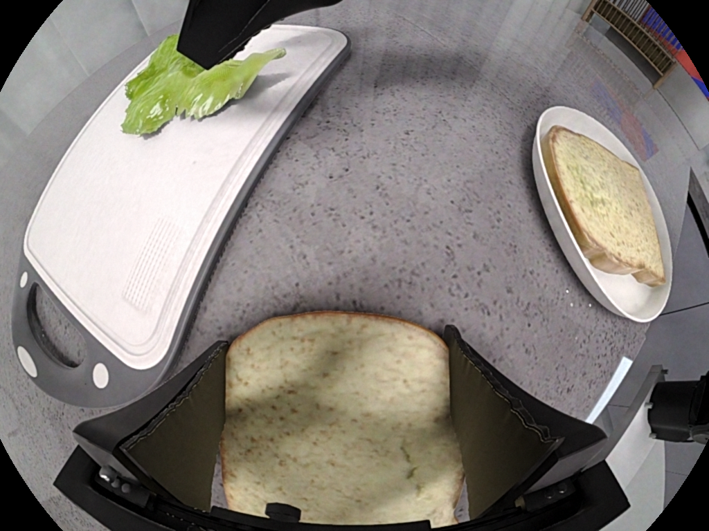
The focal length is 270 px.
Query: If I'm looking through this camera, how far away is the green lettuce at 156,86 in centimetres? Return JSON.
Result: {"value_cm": 14.2}
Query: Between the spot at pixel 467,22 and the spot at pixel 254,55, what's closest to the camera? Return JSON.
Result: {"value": "spot at pixel 254,55"}
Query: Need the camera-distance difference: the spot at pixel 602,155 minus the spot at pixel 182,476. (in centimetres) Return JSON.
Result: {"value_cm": 8.6}
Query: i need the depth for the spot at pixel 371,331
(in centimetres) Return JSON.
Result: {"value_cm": 10.3}
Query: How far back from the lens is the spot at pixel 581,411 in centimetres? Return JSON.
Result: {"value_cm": 10.9}
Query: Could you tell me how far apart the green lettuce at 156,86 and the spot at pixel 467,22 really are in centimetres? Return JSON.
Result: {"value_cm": 34.7}
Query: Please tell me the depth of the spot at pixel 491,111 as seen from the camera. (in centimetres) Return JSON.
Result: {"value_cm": 16.7}
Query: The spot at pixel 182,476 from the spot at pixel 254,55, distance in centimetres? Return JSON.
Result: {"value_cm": 20.9}
